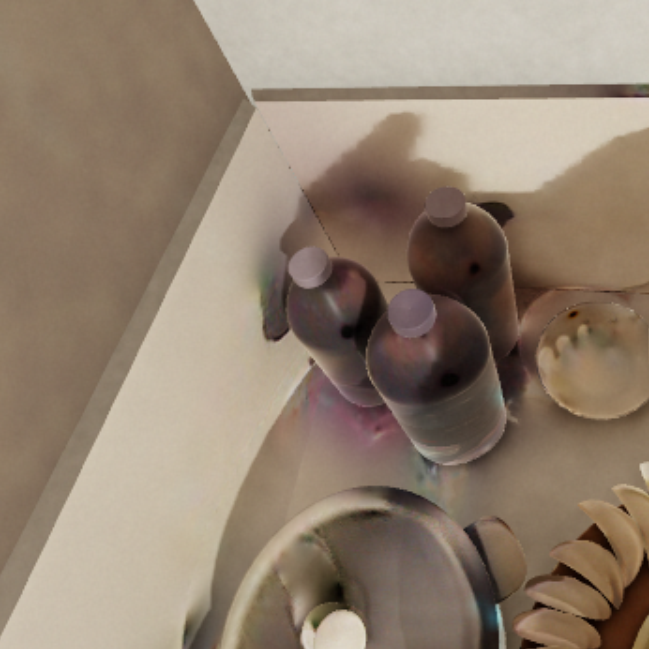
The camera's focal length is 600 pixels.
Depth order question: does the cooker near (355, 648) come after pixel (227, 554) going away from the camera? Yes or no?
no
What's the range from the camera to pixel (351, 201)?
about 823 mm
Tell me the distance from the viewpoint to pixel (588, 160).
about 623 mm
How much is the distance from pixel (434, 565) to the dark container near (466, 422)?
about 173 mm
Depth estimate for the dark container near (466, 422), please.
about 704 mm
